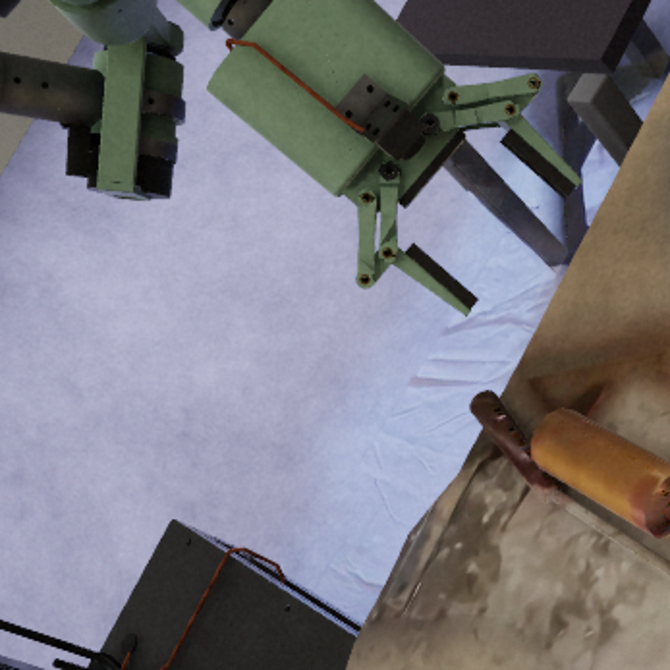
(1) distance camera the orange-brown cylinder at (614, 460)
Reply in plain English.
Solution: It's 69.0 cm away.
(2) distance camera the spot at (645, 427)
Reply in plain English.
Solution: It's 73.7 cm away.
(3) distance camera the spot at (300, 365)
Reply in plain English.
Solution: It's 220.3 cm away.
